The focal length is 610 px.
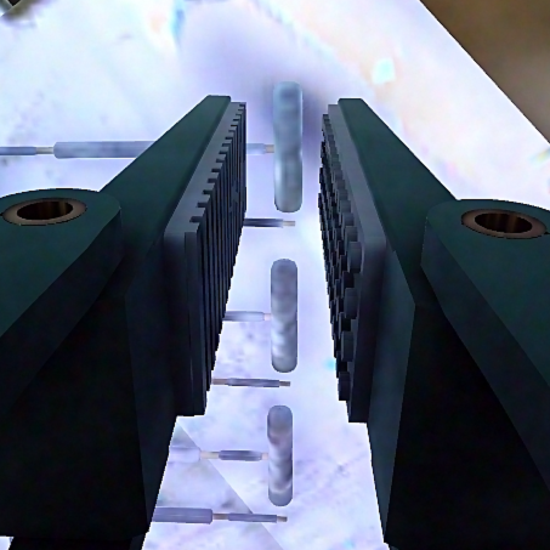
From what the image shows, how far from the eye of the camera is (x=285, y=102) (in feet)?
0.445

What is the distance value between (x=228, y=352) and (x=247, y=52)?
0.076m

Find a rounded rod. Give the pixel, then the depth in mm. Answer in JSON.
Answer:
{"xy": [285, 120], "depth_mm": 137}

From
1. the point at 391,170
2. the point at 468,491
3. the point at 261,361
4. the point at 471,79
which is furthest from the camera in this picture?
the point at 261,361

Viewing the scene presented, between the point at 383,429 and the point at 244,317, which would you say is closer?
the point at 383,429

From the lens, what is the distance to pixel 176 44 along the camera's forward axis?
0.456ft

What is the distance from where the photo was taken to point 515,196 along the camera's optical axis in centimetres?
14.7

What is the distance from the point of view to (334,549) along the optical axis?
0.181 m

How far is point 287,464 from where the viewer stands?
16.5 cm

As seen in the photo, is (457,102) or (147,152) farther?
(457,102)

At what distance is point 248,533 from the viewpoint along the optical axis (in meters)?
0.181

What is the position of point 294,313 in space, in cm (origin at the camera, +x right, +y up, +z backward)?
(0.5, -1.0, -15.2)

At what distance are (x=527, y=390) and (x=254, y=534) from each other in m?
0.169

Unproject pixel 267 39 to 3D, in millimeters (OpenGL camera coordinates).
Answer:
(-2, 54, -138)

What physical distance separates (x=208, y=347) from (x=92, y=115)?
0.096 m

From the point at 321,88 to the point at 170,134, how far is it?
64 millimetres

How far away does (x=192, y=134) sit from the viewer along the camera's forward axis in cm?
8.7

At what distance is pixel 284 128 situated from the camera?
137 mm
